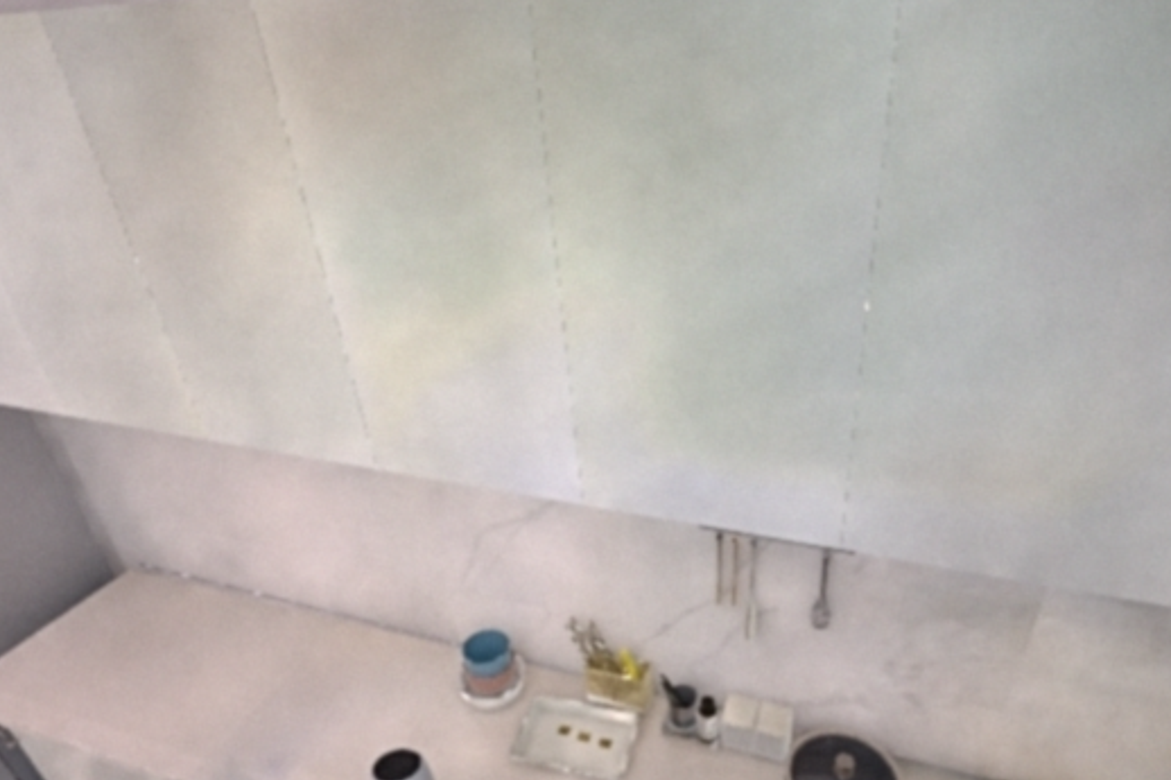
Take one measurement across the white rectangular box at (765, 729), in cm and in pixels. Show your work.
Real span ≈ 17.2 cm
Edges: (721, 719), (790, 736)
Span in the image = sqrt((790 - 721)^2 + (736 - 719)^2) = 71 px
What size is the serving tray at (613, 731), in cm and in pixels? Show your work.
Real span ≈ 29.4 cm
Edges: (522, 725), (630, 747)
Span in the image = sqrt((630 - 522)^2 + (747 - 725)^2) = 110 px
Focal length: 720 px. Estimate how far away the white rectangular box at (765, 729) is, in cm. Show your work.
Depth = focal length * real span / span in the image = 720 * 17.2 / 71 = 174.4 cm
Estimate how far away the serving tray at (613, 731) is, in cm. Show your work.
Depth = focal length * real span / span in the image = 720 * 29.4 / 110 = 192.4 cm
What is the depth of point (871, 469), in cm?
99.6
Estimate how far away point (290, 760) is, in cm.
186.4
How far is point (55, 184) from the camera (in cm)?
127.5
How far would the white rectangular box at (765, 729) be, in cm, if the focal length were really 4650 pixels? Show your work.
Depth = focal length * real span / span in the image = 4650 * 17.2 / 71 = 1126.5 cm
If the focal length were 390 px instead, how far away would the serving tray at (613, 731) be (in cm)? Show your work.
Depth = focal length * real span / span in the image = 390 * 29.4 / 110 = 104.2 cm
